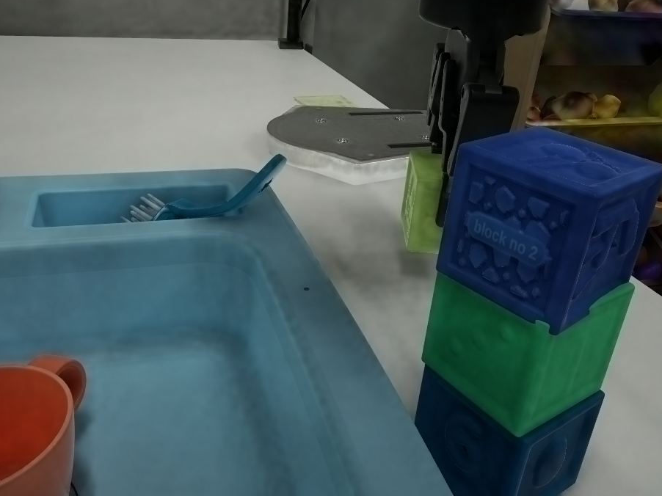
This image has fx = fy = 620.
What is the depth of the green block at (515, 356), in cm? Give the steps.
Real size ≈ 7.5 cm
Endpoints: (422, 351), (609, 361)
Apparent size = √((609 - 422)² + (361 - 351)²) = 187 px
Distance = focal length · real size / apparent size = 620 · 7.5 / 187 = 24.9 cm
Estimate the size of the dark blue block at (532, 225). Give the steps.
Real size ≈ 7.5 cm
Endpoints: (448, 199), (636, 259)
Apparent size = √((636 - 448)² + (259 - 199)²) = 197 px
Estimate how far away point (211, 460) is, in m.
0.232
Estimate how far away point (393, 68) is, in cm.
135.6
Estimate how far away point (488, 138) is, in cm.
23.3
